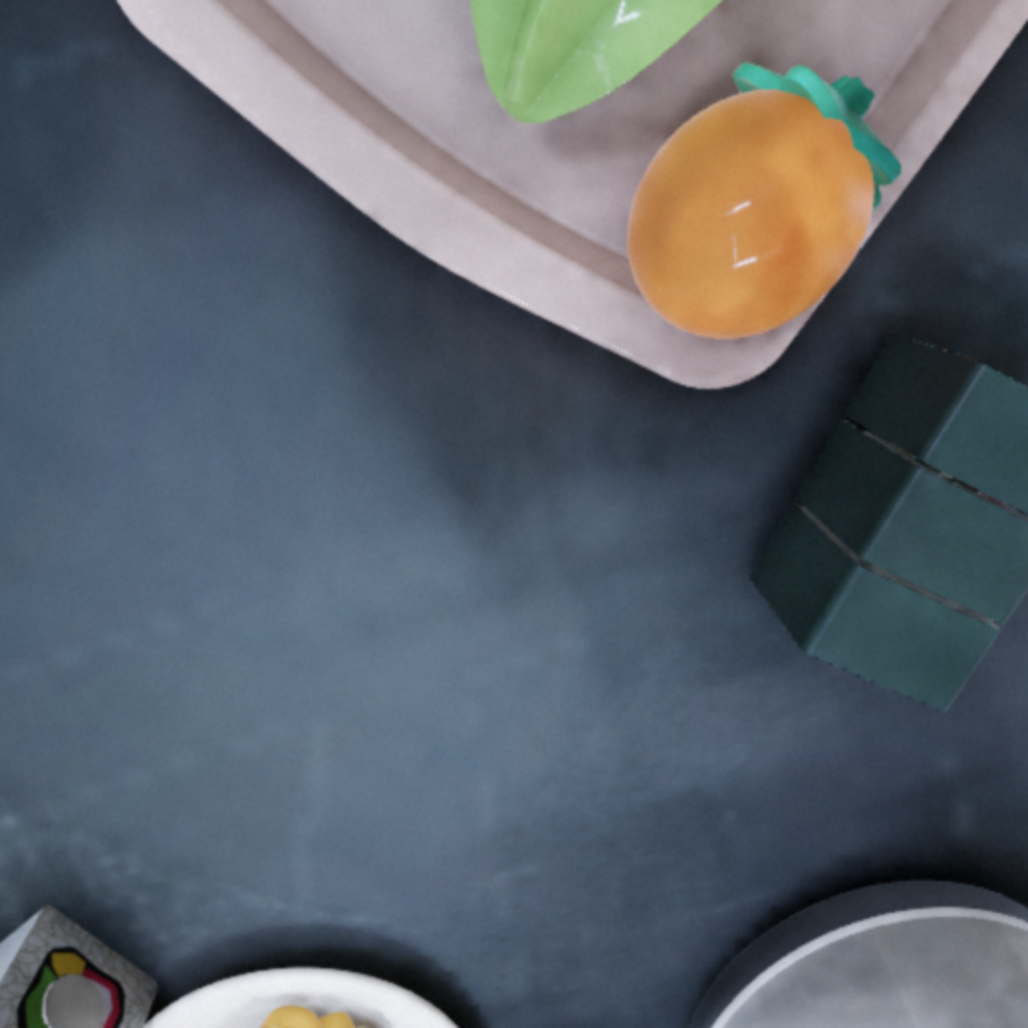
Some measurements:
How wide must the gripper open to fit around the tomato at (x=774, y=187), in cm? 3.9 cm
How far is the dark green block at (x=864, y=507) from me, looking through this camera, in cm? 17.7 cm
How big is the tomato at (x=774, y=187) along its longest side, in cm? 5.5 cm
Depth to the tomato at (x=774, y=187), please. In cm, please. 14.5 cm
